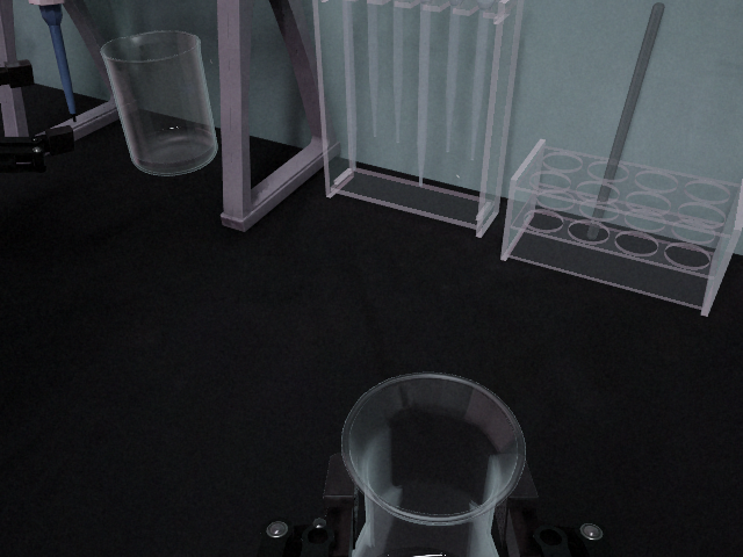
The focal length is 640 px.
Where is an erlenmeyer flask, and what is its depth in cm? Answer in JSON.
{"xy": [423, 492], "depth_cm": 20.6}
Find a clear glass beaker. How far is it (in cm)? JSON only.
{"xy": [139, 65], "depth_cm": 56.3}
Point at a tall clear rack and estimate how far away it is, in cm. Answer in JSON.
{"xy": [331, 79], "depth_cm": 54.4}
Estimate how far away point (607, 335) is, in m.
0.445
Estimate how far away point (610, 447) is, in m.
0.371
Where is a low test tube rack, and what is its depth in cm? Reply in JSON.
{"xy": [664, 276], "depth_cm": 48.5}
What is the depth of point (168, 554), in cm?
32.4
